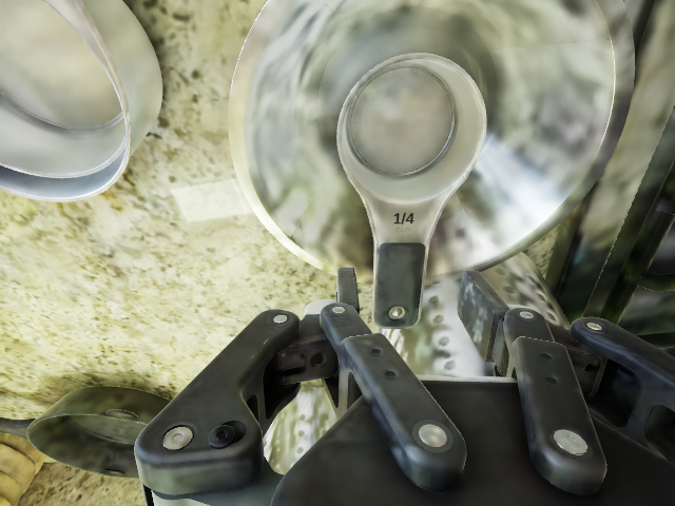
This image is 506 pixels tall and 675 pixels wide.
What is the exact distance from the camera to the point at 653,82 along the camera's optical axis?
15.6 centimetres

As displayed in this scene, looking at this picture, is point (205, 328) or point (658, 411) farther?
point (205, 328)

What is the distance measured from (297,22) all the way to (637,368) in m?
0.140

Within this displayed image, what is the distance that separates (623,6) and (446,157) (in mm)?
80

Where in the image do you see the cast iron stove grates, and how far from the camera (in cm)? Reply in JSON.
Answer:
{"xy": [645, 254], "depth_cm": 20.8}

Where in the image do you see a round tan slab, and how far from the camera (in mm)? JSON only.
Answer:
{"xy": [13, 459], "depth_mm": 401}

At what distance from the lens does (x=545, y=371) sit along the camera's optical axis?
0.088 metres

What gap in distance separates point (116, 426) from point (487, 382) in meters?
0.438

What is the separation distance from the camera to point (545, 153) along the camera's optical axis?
157 mm

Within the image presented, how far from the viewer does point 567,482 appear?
0.215 feet

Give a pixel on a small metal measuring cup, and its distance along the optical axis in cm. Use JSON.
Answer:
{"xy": [396, 120], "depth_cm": 17.4}

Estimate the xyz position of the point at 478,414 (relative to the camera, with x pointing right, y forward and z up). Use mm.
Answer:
(31, 83, -36)

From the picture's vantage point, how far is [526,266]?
22.4 centimetres

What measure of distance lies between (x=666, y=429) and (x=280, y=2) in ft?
0.523

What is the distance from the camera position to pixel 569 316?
25.8 centimetres

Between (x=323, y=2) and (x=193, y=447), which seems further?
(x=323, y=2)

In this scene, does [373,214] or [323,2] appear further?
[373,214]

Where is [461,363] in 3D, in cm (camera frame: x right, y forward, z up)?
(5.7, 17.4, -5.1)

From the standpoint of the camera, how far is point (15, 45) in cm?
15.4

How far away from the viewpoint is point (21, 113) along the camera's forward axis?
0.559 ft
